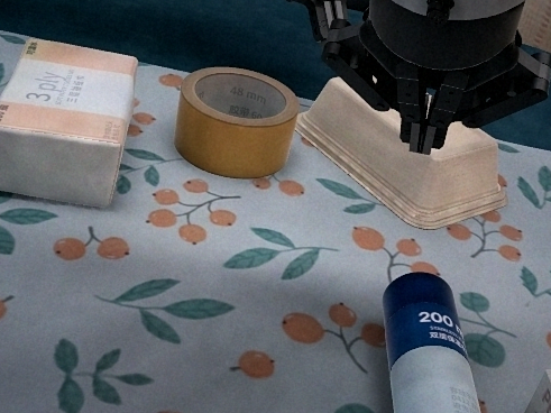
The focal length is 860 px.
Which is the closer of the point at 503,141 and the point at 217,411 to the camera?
the point at 217,411

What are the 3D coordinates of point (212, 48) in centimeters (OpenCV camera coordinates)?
(-6.5, -16.3, 88.4)

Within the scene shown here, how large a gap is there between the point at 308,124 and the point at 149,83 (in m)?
0.15

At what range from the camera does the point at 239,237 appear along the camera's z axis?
62.6cm

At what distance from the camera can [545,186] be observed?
2.543ft

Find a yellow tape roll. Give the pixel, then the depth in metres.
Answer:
(230, 102), 0.747 metres

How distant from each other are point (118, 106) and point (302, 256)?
0.572ft

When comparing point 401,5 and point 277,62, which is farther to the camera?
point 277,62

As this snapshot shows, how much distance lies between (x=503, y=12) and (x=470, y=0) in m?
0.03

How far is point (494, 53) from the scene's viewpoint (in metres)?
0.41

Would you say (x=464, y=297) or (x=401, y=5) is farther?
(x=464, y=297)

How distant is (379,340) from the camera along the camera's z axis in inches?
22.18

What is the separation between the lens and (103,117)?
61.5 centimetres

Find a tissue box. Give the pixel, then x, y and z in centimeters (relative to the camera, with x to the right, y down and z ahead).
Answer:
(89,115), at (-13.3, -6.5, 61.3)

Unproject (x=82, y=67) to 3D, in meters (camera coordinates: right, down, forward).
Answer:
(-0.151, -0.109, 0.672)

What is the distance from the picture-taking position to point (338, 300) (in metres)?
0.59

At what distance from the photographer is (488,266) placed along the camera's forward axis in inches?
25.81

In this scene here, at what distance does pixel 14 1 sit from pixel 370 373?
0.57 m

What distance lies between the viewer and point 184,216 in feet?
2.08
